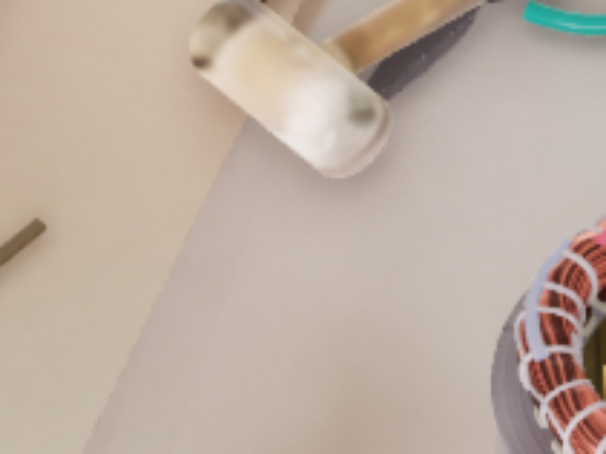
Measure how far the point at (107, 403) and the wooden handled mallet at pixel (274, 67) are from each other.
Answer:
0.5 ft
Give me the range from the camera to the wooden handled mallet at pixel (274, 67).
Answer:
5.1 ft
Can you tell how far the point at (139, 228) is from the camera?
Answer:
5.1 ft
